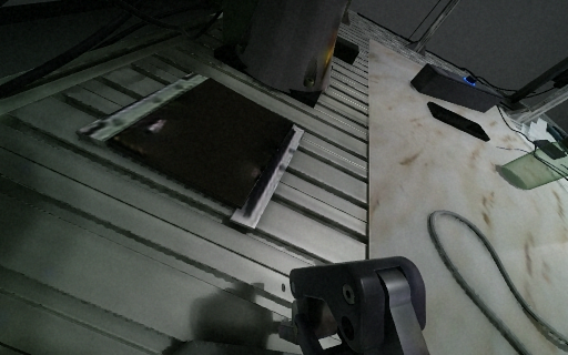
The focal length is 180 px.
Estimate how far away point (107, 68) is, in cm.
23.0
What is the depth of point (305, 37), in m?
0.27
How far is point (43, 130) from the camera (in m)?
0.17
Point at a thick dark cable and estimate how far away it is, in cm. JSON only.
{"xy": [39, 70], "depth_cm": 16.1}
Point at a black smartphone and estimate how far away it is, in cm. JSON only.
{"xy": [457, 122], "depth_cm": 46.8}
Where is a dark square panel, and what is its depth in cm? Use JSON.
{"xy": [262, 143], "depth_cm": 22.2}
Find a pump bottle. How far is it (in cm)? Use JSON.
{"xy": [543, 161], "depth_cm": 35.1}
